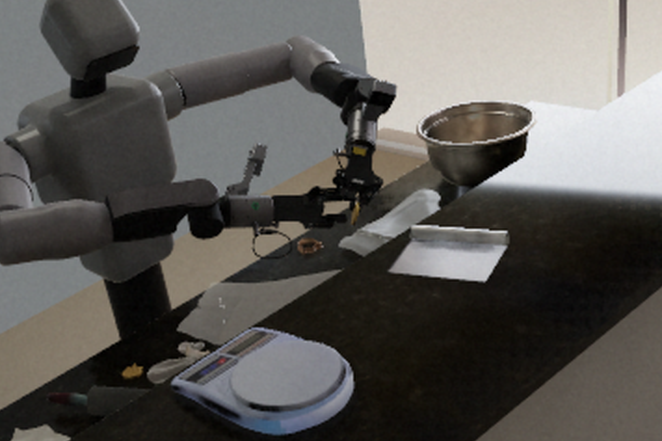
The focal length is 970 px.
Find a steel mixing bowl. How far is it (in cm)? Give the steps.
Position in the image: (471, 131)
Edges: (429, 161), (533, 109)
Apparent size = sqrt((533 - 429)^2 + (161 - 109)^2) = 116 px
Physical size ≈ 24.8 cm
Depth = focal length * physical size / apparent size = 970 * 24.8 / 116 = 207.4 cm
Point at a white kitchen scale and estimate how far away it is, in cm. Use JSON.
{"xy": [259, 374], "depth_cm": 122.1}
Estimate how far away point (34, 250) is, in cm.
156.6
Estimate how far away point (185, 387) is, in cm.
126.1
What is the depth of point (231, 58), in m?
2.055
